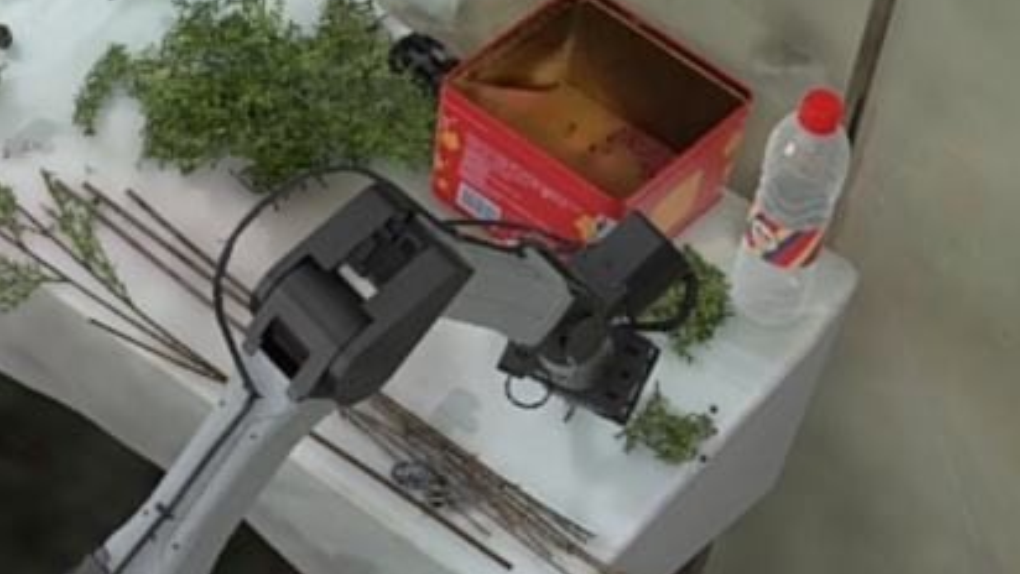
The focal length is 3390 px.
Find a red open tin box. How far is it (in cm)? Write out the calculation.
Pixel: (555, 68)
Edge pixels: (443, 80), (737, 149)
Size in the image = sqrt((737 - 443)**2 + (149 - 80)**2) = 302 px
Physical size ~ 25.3 cm
Depth = focal length * physical size / size in the image = 3390 * 25.3 / 302 = 284.0 cm
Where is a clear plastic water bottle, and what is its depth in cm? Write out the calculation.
Pixel: (761, 256)
Edge pixels: (750, 209), (828, 231)
Size in the image = sqrt((828 - 750)**2 + (231 - 209)**2) = 81 px
Physical size ~ 6.4 cm
Depth = focal length * physical size / size in the image = 3390 * 6.4 / 81 = 267.9 cm
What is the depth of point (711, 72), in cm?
280.7
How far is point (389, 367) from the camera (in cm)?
224.4
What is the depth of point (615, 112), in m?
2.91
